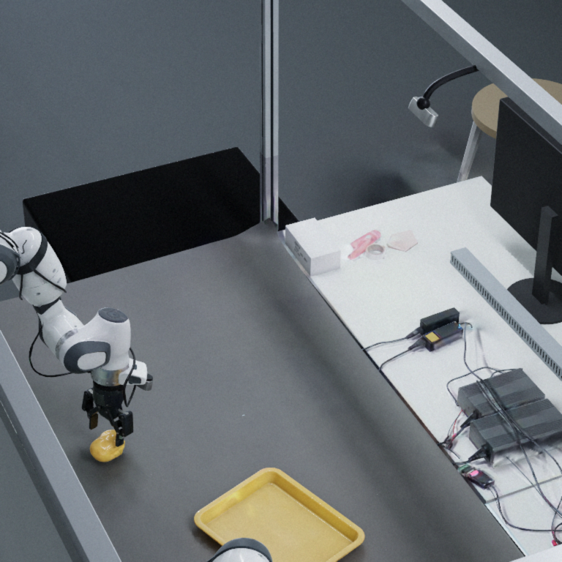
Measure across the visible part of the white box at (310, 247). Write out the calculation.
Actual span ≈ 11.1 cm
Endpoints: (297, 258), (328, 235)
Apparent span = √((328 − 297)² + (258 − 235)²) = 39 px
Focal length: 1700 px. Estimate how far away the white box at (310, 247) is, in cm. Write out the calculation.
Depth = focal length × actual span / apparent span = 1700 × 11.1 / 39 = 483.8 cm
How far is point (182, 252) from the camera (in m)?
4.794
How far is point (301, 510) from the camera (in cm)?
396.3
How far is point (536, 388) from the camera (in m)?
4.245
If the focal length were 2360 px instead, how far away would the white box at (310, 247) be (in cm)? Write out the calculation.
Depth = focal length × actual span / apparent span = 2360 × 11.1 / 39 = 671.7 cm
